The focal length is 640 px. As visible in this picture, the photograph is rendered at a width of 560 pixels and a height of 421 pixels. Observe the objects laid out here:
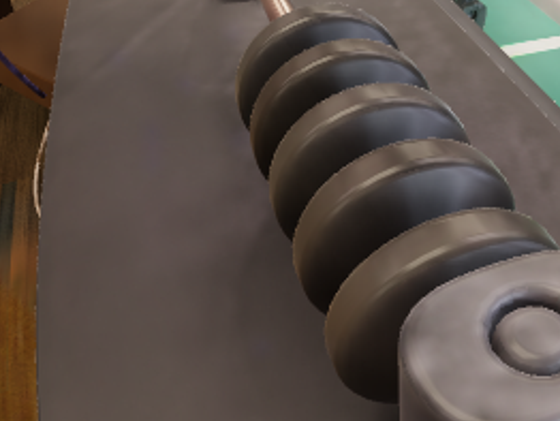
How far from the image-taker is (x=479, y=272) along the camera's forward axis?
0.059m

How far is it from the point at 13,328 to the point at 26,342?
53mm

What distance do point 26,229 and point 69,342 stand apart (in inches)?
56.08

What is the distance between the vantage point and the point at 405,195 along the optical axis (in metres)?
0.073

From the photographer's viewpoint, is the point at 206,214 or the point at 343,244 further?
the point at 206,214

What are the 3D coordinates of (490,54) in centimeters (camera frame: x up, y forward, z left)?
(4.1, 15.7, -5.4)

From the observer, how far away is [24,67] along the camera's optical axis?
1.347 m

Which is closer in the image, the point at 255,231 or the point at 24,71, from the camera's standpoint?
the point at 255,231

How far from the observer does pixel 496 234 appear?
64 millimetres

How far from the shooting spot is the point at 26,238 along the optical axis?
1.397 metres

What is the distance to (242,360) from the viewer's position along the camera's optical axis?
0.323 ft

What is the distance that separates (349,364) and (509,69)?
0.109 meters

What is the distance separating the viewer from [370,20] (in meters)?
0.105

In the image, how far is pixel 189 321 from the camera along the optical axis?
10.5 cm

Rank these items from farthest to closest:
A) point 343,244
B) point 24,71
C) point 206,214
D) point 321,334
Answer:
point 24,71 → point 206,214 → point 321,334 → point 343,244

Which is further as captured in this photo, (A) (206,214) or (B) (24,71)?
(B) (24,71)

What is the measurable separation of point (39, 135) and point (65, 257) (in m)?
1.691

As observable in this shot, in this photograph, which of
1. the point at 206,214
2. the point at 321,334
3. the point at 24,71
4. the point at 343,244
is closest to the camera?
the point at 343,244

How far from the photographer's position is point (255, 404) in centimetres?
9.2

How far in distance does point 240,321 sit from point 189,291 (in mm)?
11

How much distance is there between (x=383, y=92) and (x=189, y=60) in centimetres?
9.3

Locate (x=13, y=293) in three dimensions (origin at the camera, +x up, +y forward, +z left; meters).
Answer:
(-0.179, 1.282, 0.565)

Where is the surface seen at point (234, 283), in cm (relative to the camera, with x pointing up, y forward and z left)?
(-1.2, 11.0, 0.8)
